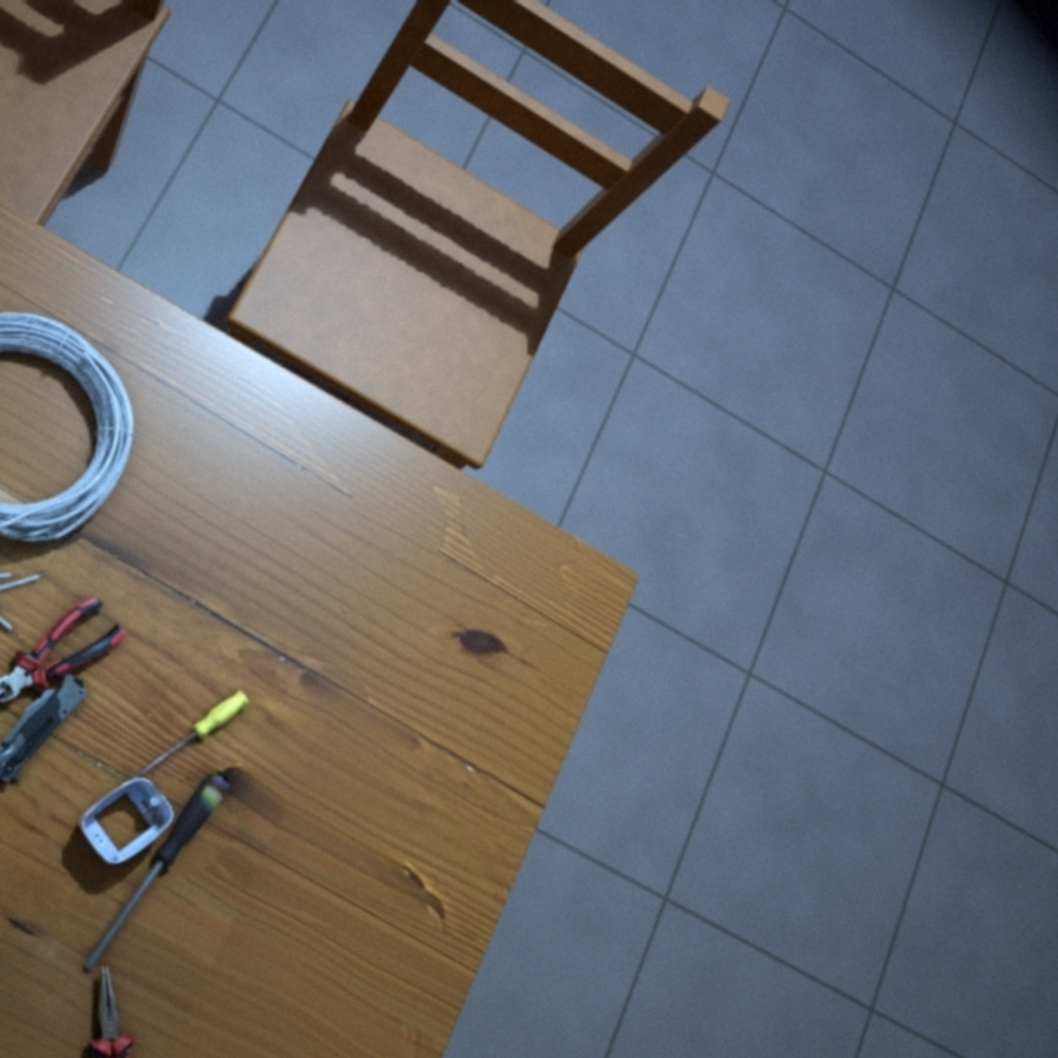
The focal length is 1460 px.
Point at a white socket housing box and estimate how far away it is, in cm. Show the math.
Location: (142, 792)
Opposite edges: (92, 846), (161, 794)
Apparent size = √((161 − 92)² + (846 − 794)²) = 86 px
True size ≈ 8.8 cm
Depth = focal length × true size / apparent size = 1460 × 8.8 / 86 = 149.4 cm
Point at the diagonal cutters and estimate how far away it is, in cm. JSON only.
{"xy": [39, 651], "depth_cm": 154.7}
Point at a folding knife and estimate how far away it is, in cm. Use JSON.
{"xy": [61, 700], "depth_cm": 155.2}
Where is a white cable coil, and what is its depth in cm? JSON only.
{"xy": [113, 391], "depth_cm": 161.5}
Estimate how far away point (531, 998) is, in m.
2.446
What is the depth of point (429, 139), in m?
2.733
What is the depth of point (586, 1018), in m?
2.468
